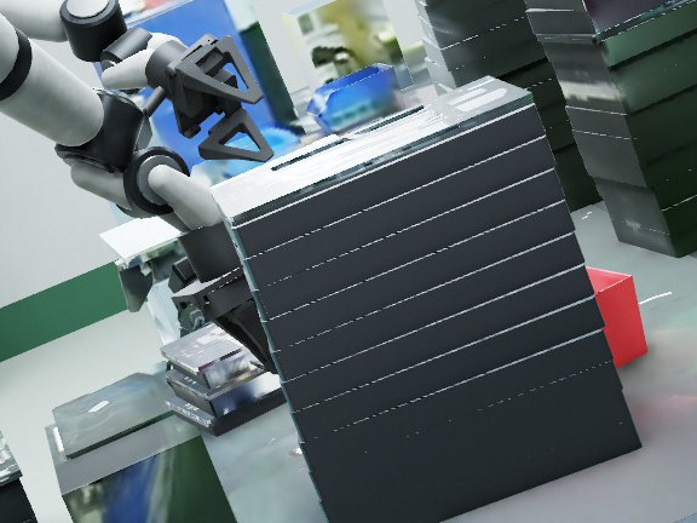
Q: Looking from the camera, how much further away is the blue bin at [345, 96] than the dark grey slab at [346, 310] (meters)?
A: 1.71 m
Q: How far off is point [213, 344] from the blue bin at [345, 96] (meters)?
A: 1.24 m
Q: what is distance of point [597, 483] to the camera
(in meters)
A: 1.61 m
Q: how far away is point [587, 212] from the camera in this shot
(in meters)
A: 2.38 m
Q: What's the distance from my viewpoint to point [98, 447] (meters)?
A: 2.45 m
